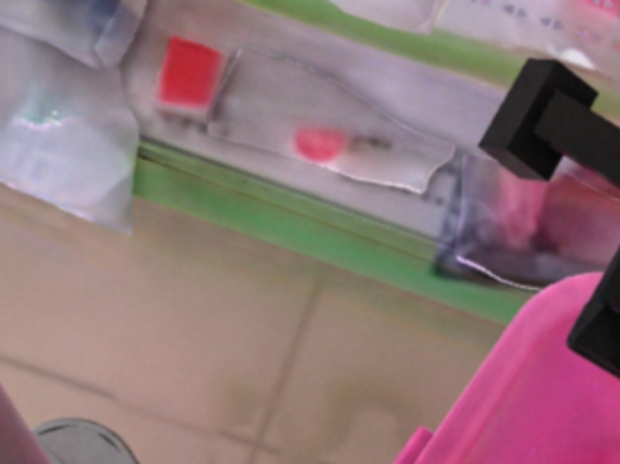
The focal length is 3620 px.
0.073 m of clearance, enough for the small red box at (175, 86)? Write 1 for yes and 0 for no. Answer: 1
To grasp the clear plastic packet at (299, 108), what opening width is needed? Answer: 0.06 m.
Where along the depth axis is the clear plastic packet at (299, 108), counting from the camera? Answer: 2.60 m.
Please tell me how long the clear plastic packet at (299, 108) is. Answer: 0.17 m.
